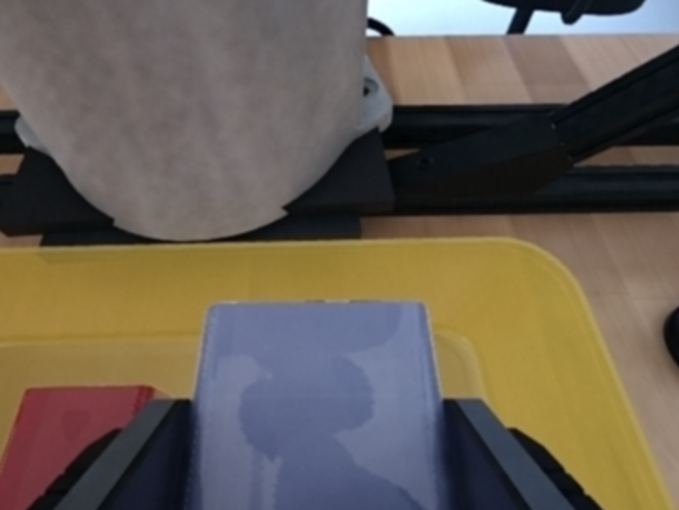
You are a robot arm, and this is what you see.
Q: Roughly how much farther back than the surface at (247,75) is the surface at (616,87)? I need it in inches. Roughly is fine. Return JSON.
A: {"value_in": 2}
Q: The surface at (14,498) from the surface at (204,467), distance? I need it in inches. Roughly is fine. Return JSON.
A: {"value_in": 4}
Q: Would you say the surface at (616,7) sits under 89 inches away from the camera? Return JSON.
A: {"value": true}
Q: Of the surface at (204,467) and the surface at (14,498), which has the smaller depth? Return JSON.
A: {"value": "surface at (204,467)"}
